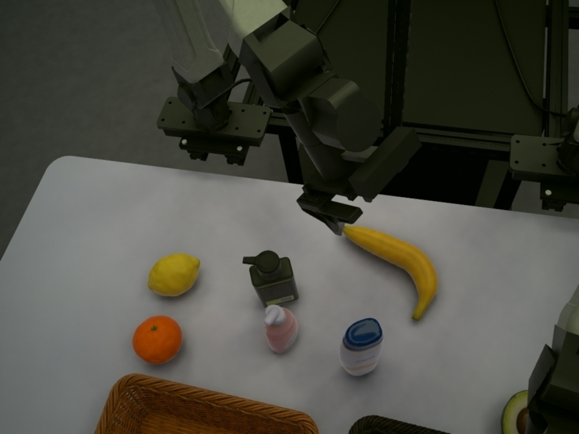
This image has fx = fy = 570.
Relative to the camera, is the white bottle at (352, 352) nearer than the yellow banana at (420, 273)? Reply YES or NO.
YES
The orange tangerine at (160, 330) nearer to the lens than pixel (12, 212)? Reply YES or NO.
YES
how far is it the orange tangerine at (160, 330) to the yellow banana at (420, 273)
~39.7 centimeters
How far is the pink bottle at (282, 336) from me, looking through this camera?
~80.5 centimeters
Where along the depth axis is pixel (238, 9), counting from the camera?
~59.4 centimeters
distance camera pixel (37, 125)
~215.1 centimeters
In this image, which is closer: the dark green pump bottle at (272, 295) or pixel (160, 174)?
the dark green pump bottle at (272, 295)
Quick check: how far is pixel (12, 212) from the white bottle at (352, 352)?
~164.1 centimeters
